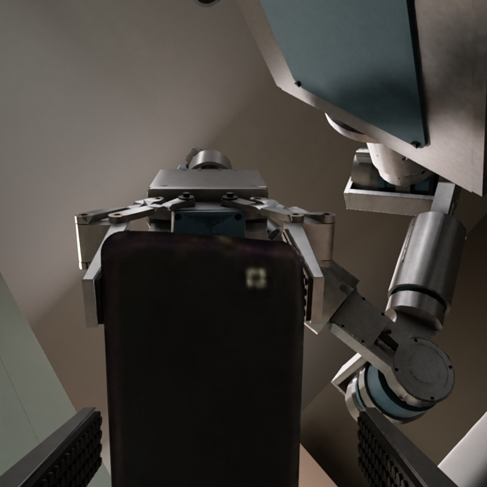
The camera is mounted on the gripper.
How far away along the pointing direction is the black rounded rectangular panel at 216,325 from the gripper fingertips (inches)?
=> 0.3 in
tcp to the spot at 419,72 along the approach axis, how far
A: 3.2 in B: 5.9 in
=> B
If the hand keeps moving straight where it points, how far until the fingertips are level with the spot at 129,216?
A: 5.9 in B: 3.1 in
=> B
For the fingers to point straight at the black rounded rectangular panel at 216,325, how much horizontal and vertical travel is needed?
A: left: 0.2 in; down: 1.5 in B: left: 0.2 in; up: 1.5 in
=> B
Give the distance from the end effector fingertips to the spot at 135,481.
A: 2.1 in B: 3.6 in C: 1.3 in
=> A
Tell me the horizontal and vertical moves to align the end effector with the spot at 129,216.
A: right: 2.3 in; down: 3.5 in B: left: 2.3 in; up: 3.5 in C: left: 2.3 in; down: 3.5 in D: right: 2.3 in; up: 3.5 in
=> B
What's the planar correction from the current tool axis to the spot at 419,72?
A: right: 5.2 in; up: 7.8 in B: right: 5.2 in; down: 7.8 in C: left: 5.2 in; down: 7.8 in D: left: 5.2 in; up: 7.8 in
=> A
